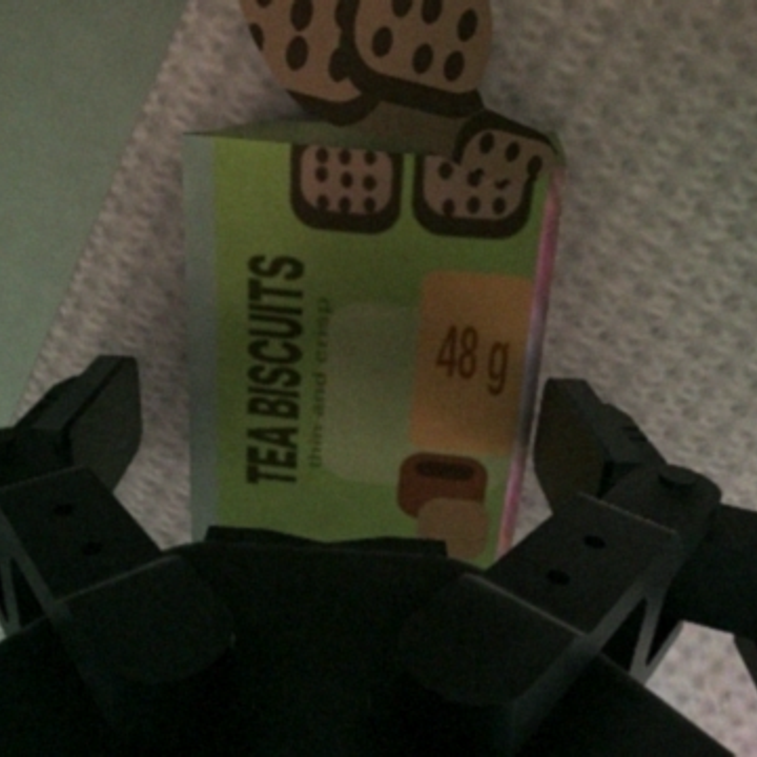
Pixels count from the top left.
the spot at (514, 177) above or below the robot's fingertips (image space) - above
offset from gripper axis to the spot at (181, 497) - 2.0in to the left, then 2.2in down
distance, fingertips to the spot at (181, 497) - 3.4in
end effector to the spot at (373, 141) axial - 0.5in
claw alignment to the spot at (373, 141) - 0.2in to the right, then 2.1in up
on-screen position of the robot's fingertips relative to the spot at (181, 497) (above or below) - above
